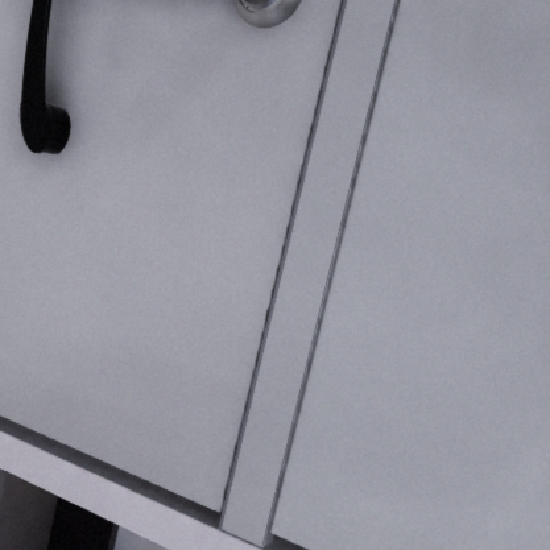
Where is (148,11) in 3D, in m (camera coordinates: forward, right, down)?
(0.257, -0.039, -0.080)

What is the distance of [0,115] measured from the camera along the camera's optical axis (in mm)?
285

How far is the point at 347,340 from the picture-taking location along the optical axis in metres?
0.223

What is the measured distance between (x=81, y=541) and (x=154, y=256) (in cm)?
71.6

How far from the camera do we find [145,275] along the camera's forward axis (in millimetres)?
255

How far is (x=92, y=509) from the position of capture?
260 mm

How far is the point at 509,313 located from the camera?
0.203 m

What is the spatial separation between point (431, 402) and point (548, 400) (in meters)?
0.029

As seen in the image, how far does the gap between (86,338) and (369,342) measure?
96 millimetres

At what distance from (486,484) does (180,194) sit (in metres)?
0.120

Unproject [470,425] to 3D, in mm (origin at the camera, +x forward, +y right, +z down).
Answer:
(206, 49, 38)

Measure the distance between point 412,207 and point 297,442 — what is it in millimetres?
71

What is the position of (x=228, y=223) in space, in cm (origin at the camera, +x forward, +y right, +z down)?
(24.2, -1.3, -1.5)

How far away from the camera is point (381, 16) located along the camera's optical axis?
220mm

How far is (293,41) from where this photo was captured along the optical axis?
0.234 m

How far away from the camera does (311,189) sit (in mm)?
228

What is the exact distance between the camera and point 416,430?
21.3 centimetres
